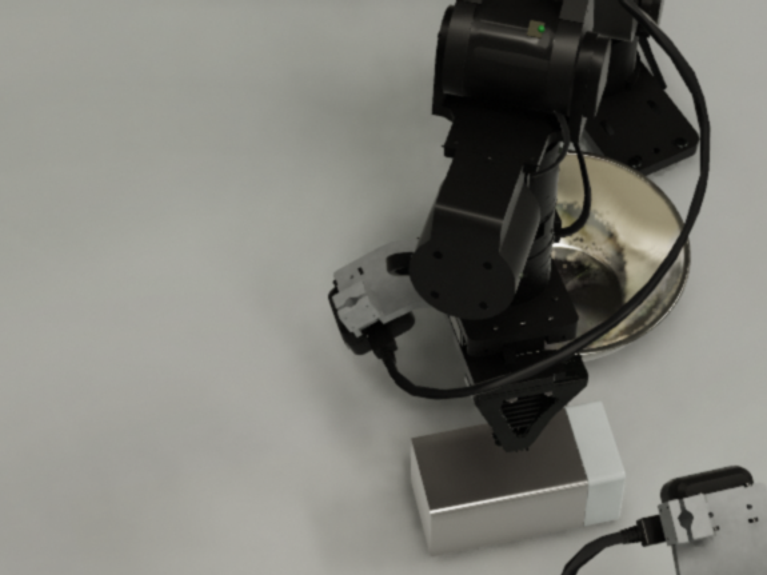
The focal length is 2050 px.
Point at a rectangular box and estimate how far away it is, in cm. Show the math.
Position in the image: (590, 446)
Endpoints: (588, 401), (607, 521)
Size in pixels = √((607 - 588)² + (521 - 401)²) = 121 px
True size ≈ 8.0 cm
Depth = focal length · true size / size in pixels = 2050 · 8.0 / 121 = 135.5 cm
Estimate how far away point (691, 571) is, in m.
0.950
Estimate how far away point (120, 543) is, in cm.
133.3
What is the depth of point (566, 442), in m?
1.299
